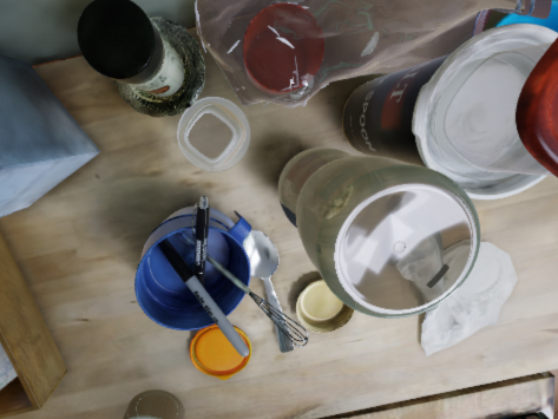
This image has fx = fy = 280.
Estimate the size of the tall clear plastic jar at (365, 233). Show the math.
True span ≈ 12.3 cm
Opposite edges: (290, 221), (477, 253)
Span in the image = √((477 - 290)² + (253 - 221)²) = 190 px
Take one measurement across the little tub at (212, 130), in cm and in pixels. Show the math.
True span ≈ 7.7 cm
Opposite edges: (187, 160), (239, 108)
Span in the image = √((239 - 187)² + (160 - 108)²) = 74 px
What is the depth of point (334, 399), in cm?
39.4
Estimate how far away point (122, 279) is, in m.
0.347
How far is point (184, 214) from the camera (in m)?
0.283
